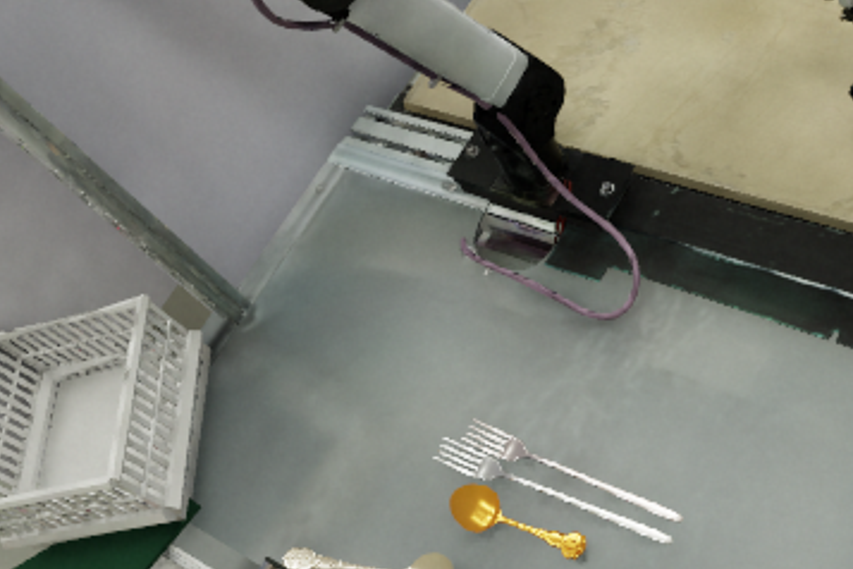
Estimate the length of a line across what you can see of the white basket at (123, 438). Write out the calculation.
Physical span ~ 23.7 cm
Edge pixels: (61, 542), (91, 310)
Span in pixels = sqrt((91 - 61)**2 + (542 - 310)**2) = 234 px
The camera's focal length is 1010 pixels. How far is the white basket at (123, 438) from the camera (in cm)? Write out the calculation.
Distance from the camera = focal length * physical span / span in pixels = 1010 * 23.7 / 234 = 102.3 cm
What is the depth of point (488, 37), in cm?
86.5
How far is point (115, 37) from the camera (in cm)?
92.4
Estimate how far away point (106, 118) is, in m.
0.944
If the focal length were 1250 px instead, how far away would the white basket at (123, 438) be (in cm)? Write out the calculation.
Distance from the camera = focal length * physical span / span in pixels = 1250 * 23.7 / 234 = 126.6 cm
